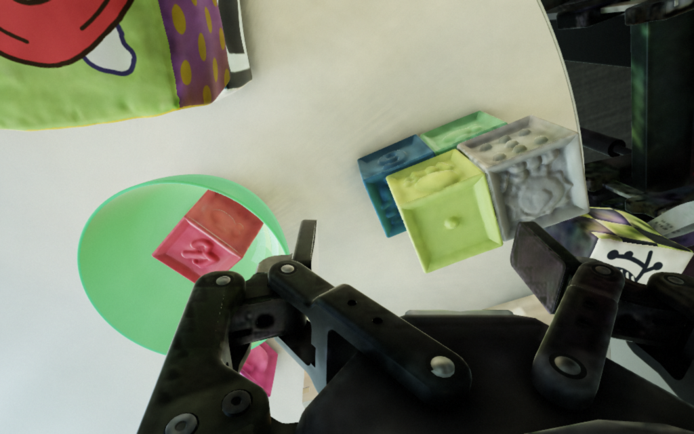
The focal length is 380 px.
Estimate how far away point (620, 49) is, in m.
0.572
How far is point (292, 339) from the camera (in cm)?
12.0
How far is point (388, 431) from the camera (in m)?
0.070
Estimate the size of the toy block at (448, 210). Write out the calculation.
True size ~ 7.4 cm
Edge pixels: (428, 159), (468, 258)
Size in the image = sqrt((468 - 428)**2 + (258 - 159)**2) = 107 px
